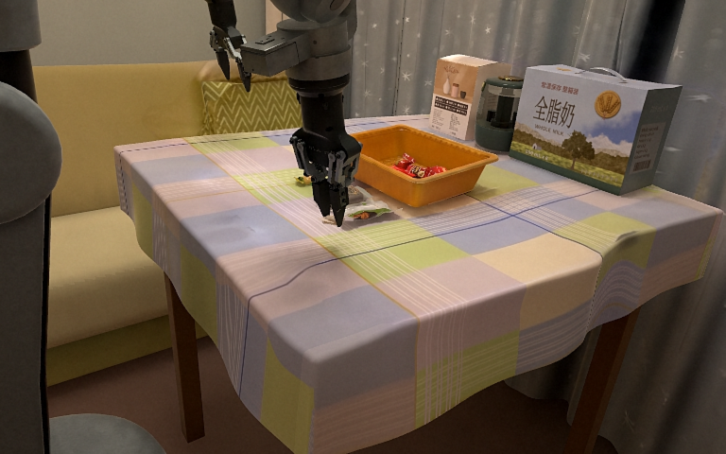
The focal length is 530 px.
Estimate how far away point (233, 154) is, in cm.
104.7
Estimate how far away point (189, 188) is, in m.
0.865
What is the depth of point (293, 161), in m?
1.039
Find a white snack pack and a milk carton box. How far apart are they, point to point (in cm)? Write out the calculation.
White snack pack: at (369, 212), depth ≈ 79.0 cm
Milk carton box: at (611, 154), depth ≈ 96.2 cm
Gap across the image ≈ 45.8 cm
Depth gap = 96.2 − 79.0 = 17.2 cm
Total distance = √(gap across the image² + depth gap²) = √(45.8² + 17.2²) = 48.9 cm
